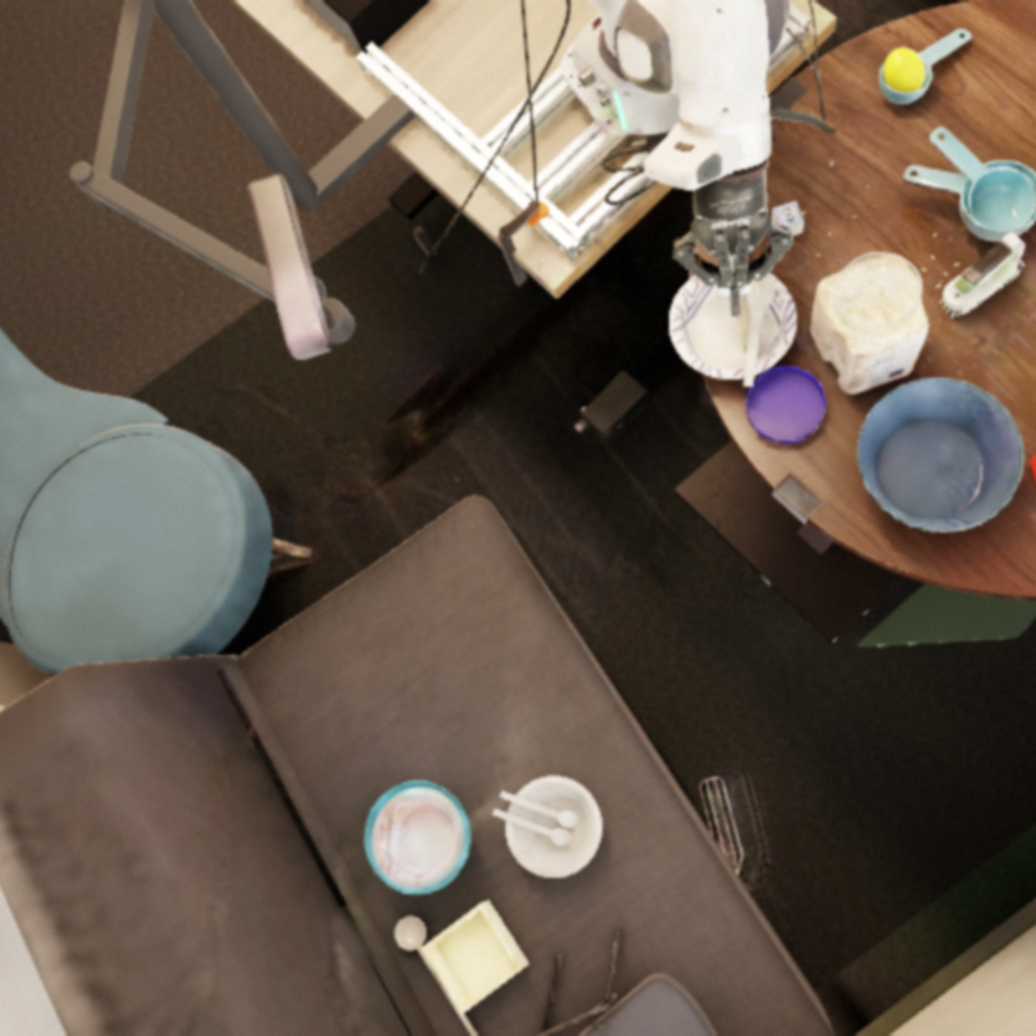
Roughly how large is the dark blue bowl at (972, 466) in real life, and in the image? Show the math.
Actual size ~ 17.4 cm
Edge pixels: (856, 455), (1023, 455)
Apparent size = 1023 - 856 = 167 px
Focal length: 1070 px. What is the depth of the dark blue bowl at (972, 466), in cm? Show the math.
Depth = focal length * actual size / apparent size = 1070 * 17.4 / 167 = 111.5 cm
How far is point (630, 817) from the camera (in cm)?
184.2
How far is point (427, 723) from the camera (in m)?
1.940
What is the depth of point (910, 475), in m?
1.211
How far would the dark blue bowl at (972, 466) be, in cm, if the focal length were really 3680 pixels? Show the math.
Depth = focal length * actual size / apparent size = 3680 * 17.4 / 167 = 383.4 cm
